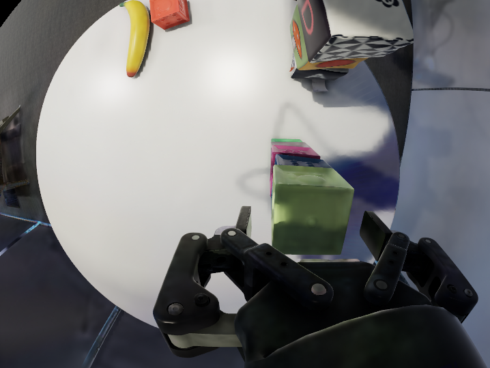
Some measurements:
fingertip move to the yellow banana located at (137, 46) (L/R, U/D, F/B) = left: 0.265 metres, up: 0.228 metres and forward: 0.209 metres
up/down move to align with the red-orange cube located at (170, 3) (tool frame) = up: 0.292 metres
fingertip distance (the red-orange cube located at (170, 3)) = 0.397 metres
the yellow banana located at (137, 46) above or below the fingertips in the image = above
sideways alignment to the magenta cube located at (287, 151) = left: 0.007 metres
